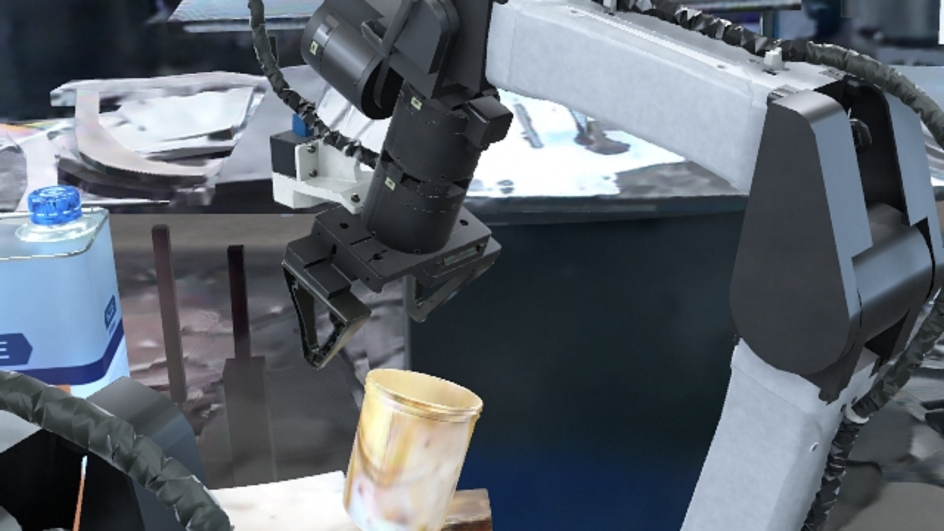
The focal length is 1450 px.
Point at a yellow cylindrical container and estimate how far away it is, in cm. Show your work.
Position in the image: (427, 444)
Edge pixels: (354, 443), (461, 466)
Size in the image = √((461 − 354)² + (466 − 443)²) = 109 px
Real size ≈ 8.7 cm
Distance from the camera = focal length × real size / size in the image = 1450 × 8.7 / 109 = 115.7 cm
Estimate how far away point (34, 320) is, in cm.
102.7
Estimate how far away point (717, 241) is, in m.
2.495
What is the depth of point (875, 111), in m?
0.690
